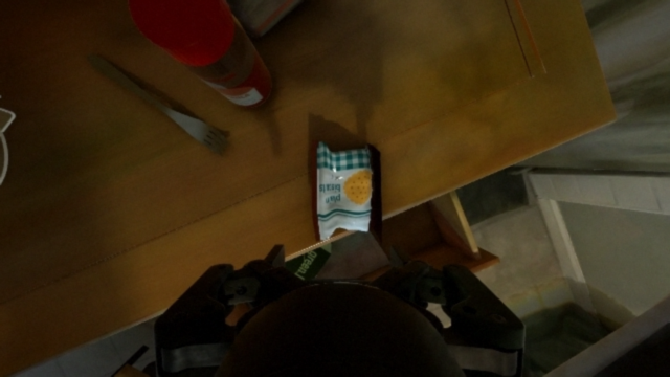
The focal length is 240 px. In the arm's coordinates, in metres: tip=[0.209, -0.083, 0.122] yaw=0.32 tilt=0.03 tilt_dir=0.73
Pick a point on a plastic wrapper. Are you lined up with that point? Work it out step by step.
Plastic wrapper: pixel (354, 183)
Going straight down, the gripper lands at: (335, 230)
Gap right in the picture ≈ 0.020 m
Gap up in the picture ≈ 0.056 m
Picture right, in the arm's axes = (cos(yaw), sin(yaw)) = (cos(0.32), sin(0.32)) = (0.949, 0.315)
Picture up, in the arm's axes = (-sin(yaw), cos(yaw)) = (-0.315, 0.949)
Move = gap right · picture right + gap up · picture up = 0.020 · (0.949, 0.315) + 0.056 · (-0.315, 0.949) = (0.001, 0.059) m
Target = tip + move = (0.209, -0.083) + (0.001, 0.059) = (0.210, -0.024) m
Distance to move = √(0.001² + 0.059²) = 0.059 m
Lined up (within 0.02 m)? 0.059 ≥ 0.02, so no
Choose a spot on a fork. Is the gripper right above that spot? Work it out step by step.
Fork: pixel (191, 123)
Going straight down, the gripper lands at: (335, 230)
Gap right in the picture ≈ -0.158 m
Gap up in the picture ≈ 0.122 m
Picture right, in the arm's axes = (cos(yaw), sin(yaw)) = (cos(0.32), sin(0.32)) = (0.949, 0.315)
Picture up, in the arm's axes = (-sin(yaw), cos(yaw)) = (-0.315, 0.949)
Move = gap right · picture right + gap up · picture up = -0.158 · (0.949, 0.315) + 0.122 · (-0.315, 0.949) = (-0.188, 0.066) m
Target = tip + move = (0.209, -0.083) + (-0.188, 0.066) = (0.021, -0.017) m
Distance to move = √((-0.188)² + 0.066²) = 0.199 m
Lined up (within 0.02 m)? 0.199 ≥ 0.02, so no
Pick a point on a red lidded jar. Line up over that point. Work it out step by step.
Red lidded jar: pixel (253, 81)
Going straight down, the gripper lands at: (335, 230)
Gap right in the picture ≈ -0.074 m
Gap up in the picture ≈ 0.149 m
Picture right, in the arm's axes = (cos(yaw), sin(yaw)) = (cos(0.32), sin(0.32)) = (0.949, 0.315)
Picture up, in the arm's axes = (-sin(yaw), cos(yaw)) = (-0.315, 0.949)
Move = gap right · picture right + gap up · picture up = -0.074 · (0.949, 0.315) + 0.149 · (-0.315, 0.949) = (-0.117, 0.118) m
Target = tip + move = (0.209, -0.083) + (-0.117, 0.118) = (0.092, 0.035) m
Distance to move = √((-0.117)² + 0.118²) = 0.166 m
Lined up to begin with (within 0.02 m)? 0.166 ≥ 0.02, so no
